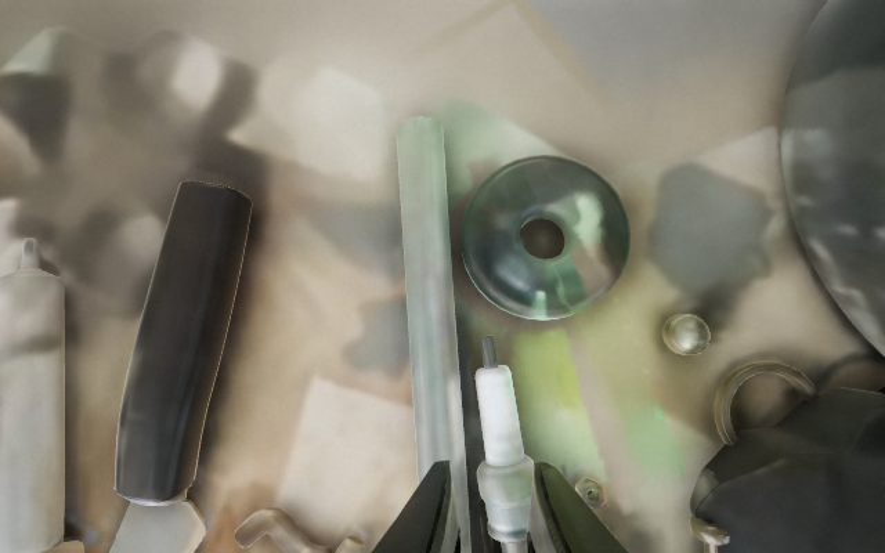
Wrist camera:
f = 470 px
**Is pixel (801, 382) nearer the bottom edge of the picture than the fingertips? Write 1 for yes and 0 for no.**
0

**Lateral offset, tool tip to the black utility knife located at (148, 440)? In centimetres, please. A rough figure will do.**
9 centimetres to the left

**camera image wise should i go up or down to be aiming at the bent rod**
Down

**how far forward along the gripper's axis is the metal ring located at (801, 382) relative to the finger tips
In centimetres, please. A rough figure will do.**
4 centimetres

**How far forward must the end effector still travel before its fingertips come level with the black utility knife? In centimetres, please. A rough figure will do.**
2 centimetres

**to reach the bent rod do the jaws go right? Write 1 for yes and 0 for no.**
0

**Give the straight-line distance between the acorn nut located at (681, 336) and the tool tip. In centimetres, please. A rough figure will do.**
7 centimetres

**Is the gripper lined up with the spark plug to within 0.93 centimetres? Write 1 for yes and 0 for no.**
0

